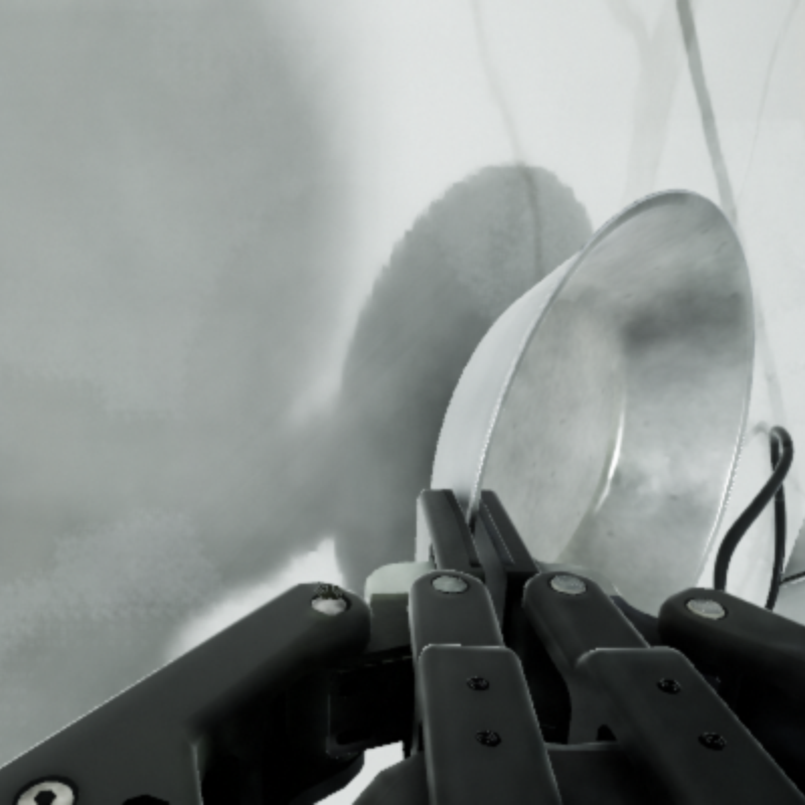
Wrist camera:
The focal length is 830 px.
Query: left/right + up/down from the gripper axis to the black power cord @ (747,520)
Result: 6.4in to the right, 3.1in down.
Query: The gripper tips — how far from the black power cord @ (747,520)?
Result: Approximately 9.9in.
